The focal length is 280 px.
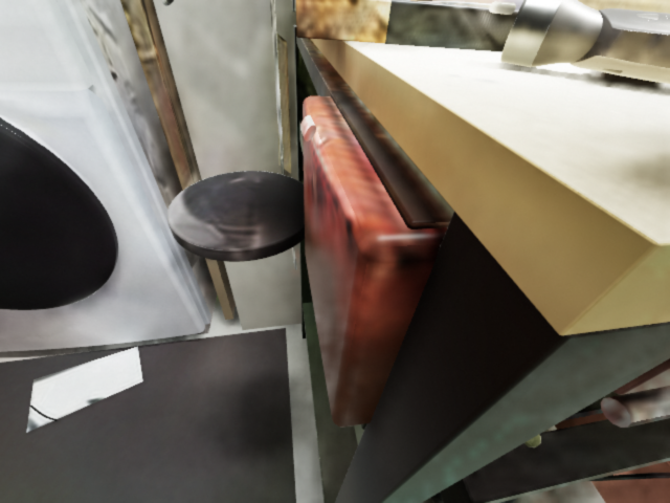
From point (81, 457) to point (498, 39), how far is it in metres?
1.199

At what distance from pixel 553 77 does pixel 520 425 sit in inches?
5.08

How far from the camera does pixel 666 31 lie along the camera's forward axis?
0.315 ft

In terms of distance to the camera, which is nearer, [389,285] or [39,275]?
[389,285]

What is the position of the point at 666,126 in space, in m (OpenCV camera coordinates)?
(0.079, -0.030, 0.067)

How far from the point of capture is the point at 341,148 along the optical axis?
0.387 ft

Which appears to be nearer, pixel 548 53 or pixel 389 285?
pixel 389 285

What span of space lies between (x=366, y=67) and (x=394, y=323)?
11.0cm

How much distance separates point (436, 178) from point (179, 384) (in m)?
1.100

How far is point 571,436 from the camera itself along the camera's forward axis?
0.165 metres

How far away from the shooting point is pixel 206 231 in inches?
10.38

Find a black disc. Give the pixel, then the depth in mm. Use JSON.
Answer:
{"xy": [263, 227], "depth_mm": 273}

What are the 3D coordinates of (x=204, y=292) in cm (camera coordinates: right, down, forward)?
(-48.7, 15.4, 105.3)

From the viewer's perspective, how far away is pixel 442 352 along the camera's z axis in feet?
0.258

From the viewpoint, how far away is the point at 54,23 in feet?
1.427

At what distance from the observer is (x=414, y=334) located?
96 mm

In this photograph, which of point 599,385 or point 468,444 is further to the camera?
point 468,444

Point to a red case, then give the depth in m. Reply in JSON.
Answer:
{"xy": [357, 222], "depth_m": 0.083}

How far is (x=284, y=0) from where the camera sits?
486 mm
